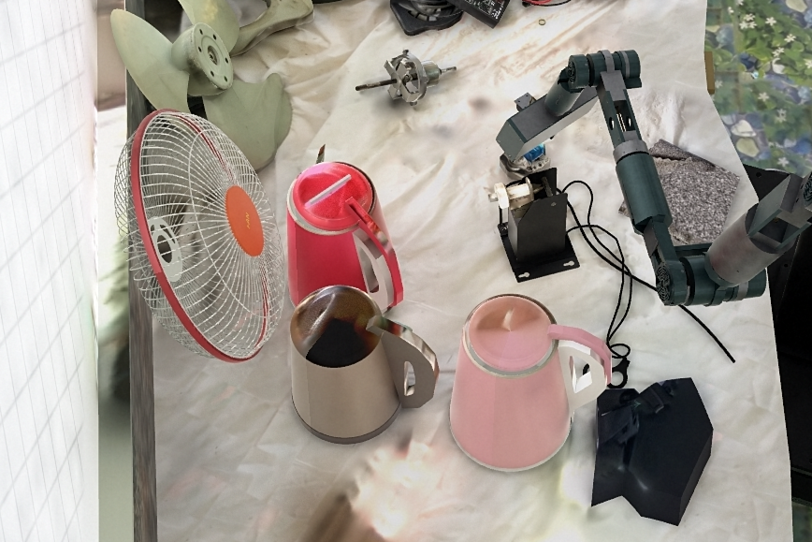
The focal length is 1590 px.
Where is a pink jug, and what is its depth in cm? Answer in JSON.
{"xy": [504, 408], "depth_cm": 208.7}
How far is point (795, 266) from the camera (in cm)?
247.3
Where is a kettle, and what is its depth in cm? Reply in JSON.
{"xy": [331, 342], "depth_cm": 209.1}
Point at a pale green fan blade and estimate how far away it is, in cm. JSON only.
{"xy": [209, 72], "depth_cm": 241.6}
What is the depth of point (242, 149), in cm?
247.0
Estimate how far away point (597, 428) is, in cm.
222.0
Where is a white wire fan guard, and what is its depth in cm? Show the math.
Pixel: (248, 242)
Endpoints: (158, 110), (241, 362)
Size in the image = √((241 - 158)² + (362 - 110)²) = 265 px
True size ≈ 36.2 cm
Depth = focal length · true size / size in the image = 1590 · 36.2 / 265 = 217.2 cm
